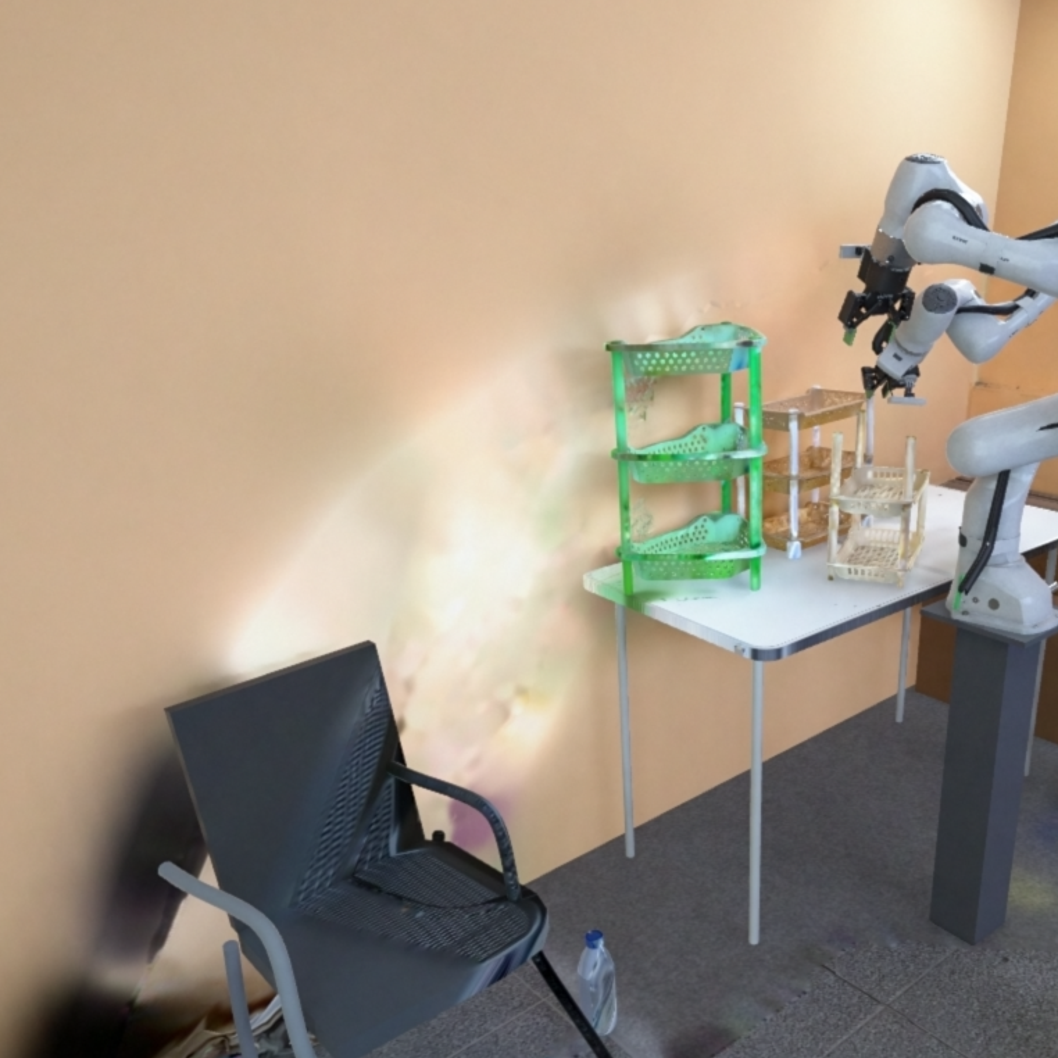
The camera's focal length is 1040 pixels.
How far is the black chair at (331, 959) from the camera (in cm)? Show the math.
Physical size ≈ 52.6 cm
Edges: (232, 1006), (517, 872)
Size in pixels = √((517 - 232)² + (1006 - 872)²) = 315 px
Depth = focal length · physical size / size in pixels = 1040 · 52.6 / 315 = 173.7 cm
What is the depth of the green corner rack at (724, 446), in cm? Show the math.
Physical size ≈ 53.7 cm
Edges: (684, 333), (692, 578)
Size in pixels = √((692 - 684)² + (578 - 333)²) = 245 px
Depth = focal length · physical size / size in pixels = 1040 · 53.7 / 245 = 228.0 cm
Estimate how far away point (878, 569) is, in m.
2.21
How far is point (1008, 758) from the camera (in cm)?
212.1
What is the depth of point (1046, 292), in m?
1.68
